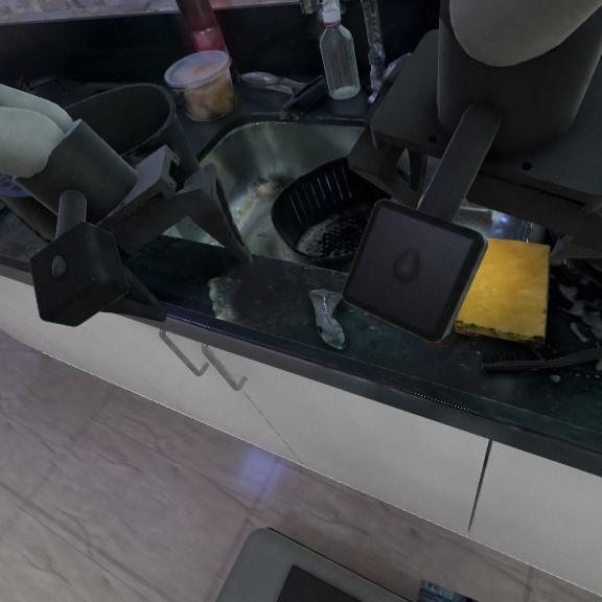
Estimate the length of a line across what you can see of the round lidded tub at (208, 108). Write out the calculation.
Real size ≈ 9.1 cm
Edge pixels: (186, 106), (233, 89)
Size in pixels = √((233 − 186)² + (106 − 89)²) = 50 px
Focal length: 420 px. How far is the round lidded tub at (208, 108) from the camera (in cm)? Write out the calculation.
Distance from the camera = focal length × real size ÷ size in pixels = 420 × 9.1 ÷ 50 = 76.4 cm
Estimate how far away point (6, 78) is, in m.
1.175
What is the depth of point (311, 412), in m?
0.686
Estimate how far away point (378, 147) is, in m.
0.200
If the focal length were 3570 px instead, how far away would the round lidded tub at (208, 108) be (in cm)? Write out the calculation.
Distance from the camera = focal length × real size ÷ size in pixels = 3570 × 9.1 ÷ 50 = 649.7 cm
